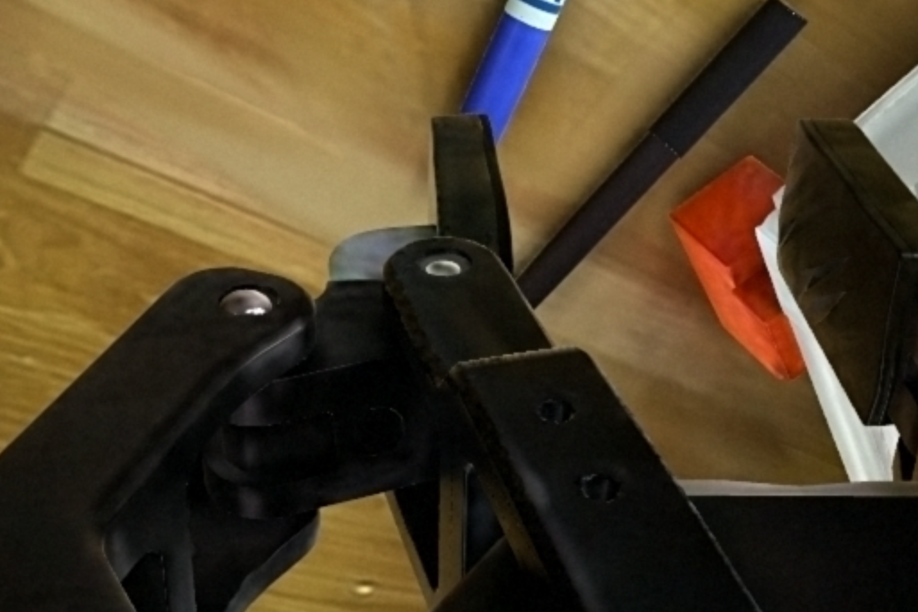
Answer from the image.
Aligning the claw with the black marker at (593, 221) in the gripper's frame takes 1.1 in to the right and 4.4 in down.
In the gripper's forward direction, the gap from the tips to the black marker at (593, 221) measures 7.6 in.
